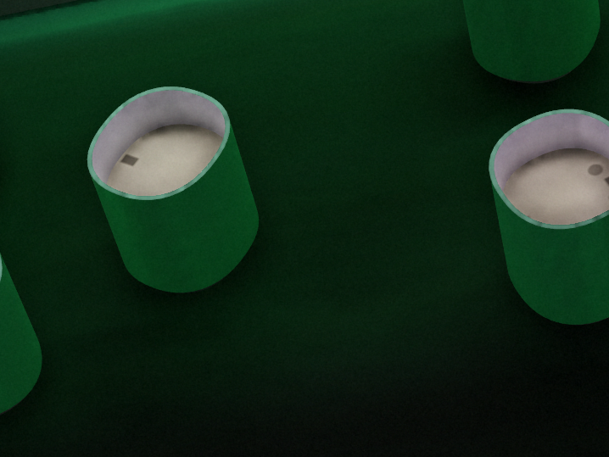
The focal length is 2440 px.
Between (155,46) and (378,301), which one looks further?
(155,46)

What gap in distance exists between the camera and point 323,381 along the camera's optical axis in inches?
19.83

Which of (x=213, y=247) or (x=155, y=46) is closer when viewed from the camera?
(x=213, y=247)

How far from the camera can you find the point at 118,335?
20.52 inches

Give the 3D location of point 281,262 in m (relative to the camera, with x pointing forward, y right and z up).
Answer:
(0.526, -0.005, -0.007)

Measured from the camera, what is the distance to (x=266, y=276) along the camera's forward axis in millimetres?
524

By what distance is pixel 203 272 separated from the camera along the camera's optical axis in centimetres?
51.5

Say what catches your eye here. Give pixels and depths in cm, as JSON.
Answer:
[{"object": "green cylinder", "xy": [579, 264], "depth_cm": 48.0}]

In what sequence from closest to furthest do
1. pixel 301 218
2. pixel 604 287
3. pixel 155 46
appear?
pixel 604 287 < pixel 301 218 < pixel 155 46

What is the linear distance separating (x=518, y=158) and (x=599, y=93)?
53 millimetres

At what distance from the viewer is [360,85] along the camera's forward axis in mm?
555

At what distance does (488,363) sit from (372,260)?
0.04m

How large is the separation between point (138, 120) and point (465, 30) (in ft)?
0.28

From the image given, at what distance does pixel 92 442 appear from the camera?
50.4cm

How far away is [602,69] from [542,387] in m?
0.09

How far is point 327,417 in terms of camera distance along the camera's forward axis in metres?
0.50

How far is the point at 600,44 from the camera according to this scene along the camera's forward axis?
21.63 inches

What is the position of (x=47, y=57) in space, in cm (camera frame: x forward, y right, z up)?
(57.9, -6.1, 4.1)
